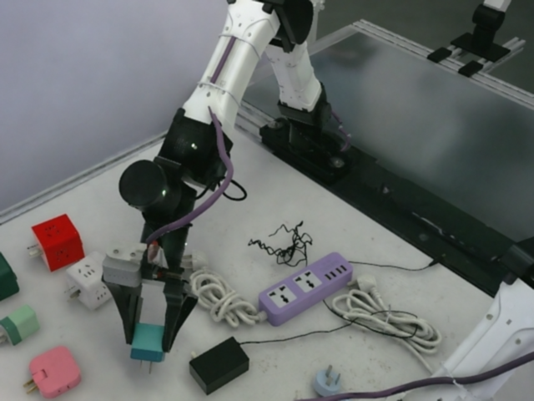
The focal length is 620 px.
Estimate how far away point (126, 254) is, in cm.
68.1
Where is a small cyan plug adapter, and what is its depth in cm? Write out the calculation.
Pixel: (151, 342)
Edges: (131, 345), (162, 350)
Size in the image = √((162 - 131)² + (350 - 345)²) = 31 px
True size ≈ 4.0 cm
Distance = focal length × true size / size in the image = 620 × 4.0 / 31 = 80.0 cm
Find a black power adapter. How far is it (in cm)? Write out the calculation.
Pixel: (228, 367)
Edges: (193, 377), (241, 347)
Size in the image = √((241 - 193)² + (377 - 347)²) = 57 px
True size ≈ 7.7 cm
Distance = focal length × true size / size in the image = 620 × 7.7 / 57 = 83.8 cm
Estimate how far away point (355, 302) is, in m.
0.958
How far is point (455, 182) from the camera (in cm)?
118.9
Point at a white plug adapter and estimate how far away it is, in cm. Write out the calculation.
Pixel: (97, 291)
Edges: (80, 260), (91, 309)
Size in the image = √((91 - 80)² + (309 - 260)²) = 50 px
True size ≈ 7.7 cm
Distance = focal length × true size / size in the image = 620 × 7.7 / 50 = 95.5 cm
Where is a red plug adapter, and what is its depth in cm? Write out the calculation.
Pixel: (60, 254)
Edges: (44, 221), (62, 267)
Size in the image = √((62 - 44)² + (267 - 221)²) = 49 px
True size ≈ 8.0 cm
Distance = focal length × true size / size in the image = 620 × 8.0 / 49 = 101.2 cm
